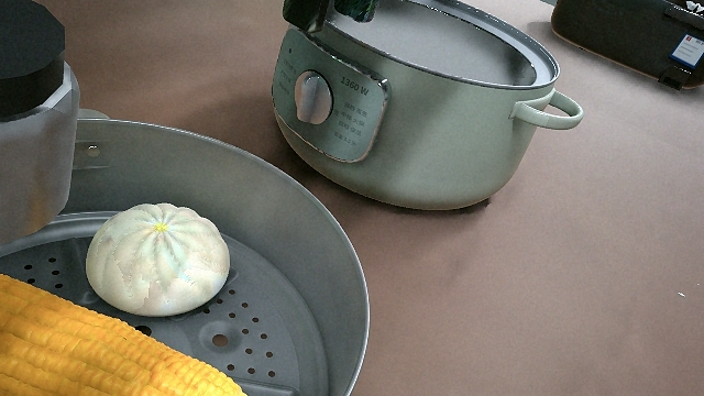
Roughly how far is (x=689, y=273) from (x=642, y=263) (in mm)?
51

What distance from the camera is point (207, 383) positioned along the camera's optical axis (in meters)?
0.24

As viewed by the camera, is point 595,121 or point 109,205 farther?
point 595,121

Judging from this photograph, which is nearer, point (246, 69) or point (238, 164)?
point (238, 164)

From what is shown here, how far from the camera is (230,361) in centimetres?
30.1

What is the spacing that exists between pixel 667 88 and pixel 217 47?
0.90m

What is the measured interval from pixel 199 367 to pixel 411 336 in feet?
0.53

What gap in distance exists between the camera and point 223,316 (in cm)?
32.5

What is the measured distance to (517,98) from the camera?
0.41 m

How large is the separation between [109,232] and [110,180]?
54mm

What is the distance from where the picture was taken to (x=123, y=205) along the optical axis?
359 millimetres

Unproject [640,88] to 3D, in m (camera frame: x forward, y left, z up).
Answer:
(1.009, -0.547, 0.207)

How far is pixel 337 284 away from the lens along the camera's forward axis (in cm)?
29.9

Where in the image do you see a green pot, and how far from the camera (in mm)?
(447, 145), 412 mm

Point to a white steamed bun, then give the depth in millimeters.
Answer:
(125, 259), 293 millimeters

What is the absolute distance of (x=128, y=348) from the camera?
0.767 feet

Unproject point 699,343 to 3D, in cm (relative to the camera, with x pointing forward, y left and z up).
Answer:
(43.4, -28.3, -11.9)

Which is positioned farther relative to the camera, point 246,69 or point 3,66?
point 246,69

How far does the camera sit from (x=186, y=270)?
30.1cm
